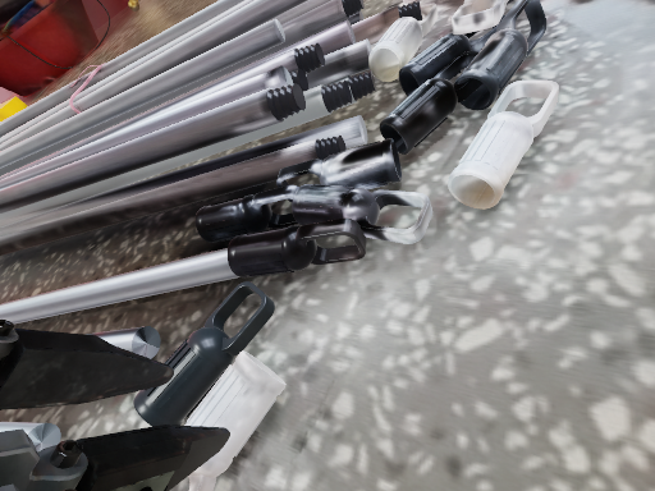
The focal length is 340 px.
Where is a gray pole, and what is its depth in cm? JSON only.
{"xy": [118, 287], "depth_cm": 24.6}
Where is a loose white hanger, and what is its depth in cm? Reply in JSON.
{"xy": [470, 179], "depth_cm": 19.1}
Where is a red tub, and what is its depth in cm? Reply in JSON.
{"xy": [49, 28], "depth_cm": 101.3}
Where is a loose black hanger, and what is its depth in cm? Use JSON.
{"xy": [366, 165], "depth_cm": 20.5}
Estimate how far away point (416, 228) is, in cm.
17.0
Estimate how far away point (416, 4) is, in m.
0.281
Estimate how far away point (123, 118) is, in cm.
47.2
